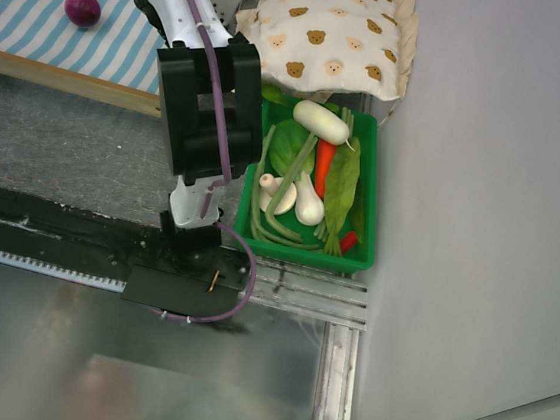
1. Camera-to-pixel x=164, y=71 range?
A: 27.1 in
B: 9.0 in
C: 15.6 in
D: 47.2 in
C
2. the depth at pixel x=41, y=286?
A: 86.3 in
B: 28.8 in
C: 49.8 in
D: 149.5 in
B
3. How far into the scene is the white bear print pillow near x=330, y=48, counting from the camera?
A: 11.9 in
B: 36.3 in
C: 20.8 in
B
4. Please tell me the depth of the green beans near x=271, y=204 as seen from the camera.
A: 54.9 in
B: 32.2 in
C: 93.8 in
D: 18.8 in
B
5. For this image, determine the depth of the purple onion near x=84, y=17.
A: 49.6 in
B: 35.4 in
C: 69.6 in
B
6. Would you say the long green leafy vegetable near x=337, y=180 lies more than 70 in from where the camera is?
A: Yes
B: No
B
